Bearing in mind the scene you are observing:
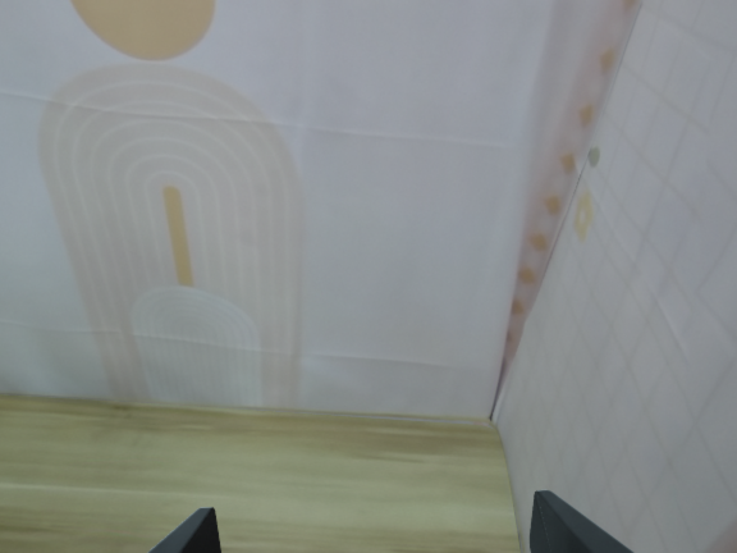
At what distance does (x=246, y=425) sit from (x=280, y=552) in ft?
0.583

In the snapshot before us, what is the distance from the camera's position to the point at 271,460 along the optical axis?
2.218 ft

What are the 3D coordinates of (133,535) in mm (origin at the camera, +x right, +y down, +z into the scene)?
(-262, 291, 597)

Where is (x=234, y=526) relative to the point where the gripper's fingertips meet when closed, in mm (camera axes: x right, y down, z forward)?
(-154, 238, 503)

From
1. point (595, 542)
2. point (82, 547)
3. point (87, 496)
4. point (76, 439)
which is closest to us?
point (595, 542)

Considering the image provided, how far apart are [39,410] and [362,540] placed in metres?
0.469

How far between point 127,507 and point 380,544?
0.297 meters

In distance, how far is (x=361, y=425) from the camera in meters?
0.722

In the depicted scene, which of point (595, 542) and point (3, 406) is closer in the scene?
point (595, 542)

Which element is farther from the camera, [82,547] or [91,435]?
[91,435]

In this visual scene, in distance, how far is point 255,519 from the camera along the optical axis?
2.022 feet

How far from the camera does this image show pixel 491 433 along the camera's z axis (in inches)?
28.36

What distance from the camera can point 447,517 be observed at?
62.6 cm

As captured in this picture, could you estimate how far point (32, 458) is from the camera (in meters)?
0.665

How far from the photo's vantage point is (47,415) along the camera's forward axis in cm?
71.6

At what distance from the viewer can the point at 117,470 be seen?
0.657 m

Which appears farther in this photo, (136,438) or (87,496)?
(136,438)

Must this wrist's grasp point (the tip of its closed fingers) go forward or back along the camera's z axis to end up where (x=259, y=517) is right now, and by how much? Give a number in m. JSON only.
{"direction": "forward", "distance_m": 0.512}

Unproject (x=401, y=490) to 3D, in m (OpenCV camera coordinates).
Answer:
(0.040, 0.265, 0.650)

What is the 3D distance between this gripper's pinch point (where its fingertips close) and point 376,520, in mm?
567

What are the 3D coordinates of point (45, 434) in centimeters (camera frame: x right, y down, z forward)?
(-41.8, 20.6, 69.3)

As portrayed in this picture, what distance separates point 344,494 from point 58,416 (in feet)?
1.312

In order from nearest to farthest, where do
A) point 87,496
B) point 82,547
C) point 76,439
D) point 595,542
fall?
point 595,542, point 82,547, point 87,496, point 76,439

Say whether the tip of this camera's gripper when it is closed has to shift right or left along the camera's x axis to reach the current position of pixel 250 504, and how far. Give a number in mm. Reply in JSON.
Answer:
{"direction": "left", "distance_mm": 141}

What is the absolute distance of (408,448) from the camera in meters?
0.697

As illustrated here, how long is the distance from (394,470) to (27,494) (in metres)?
0.436

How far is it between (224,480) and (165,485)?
0.069 meters
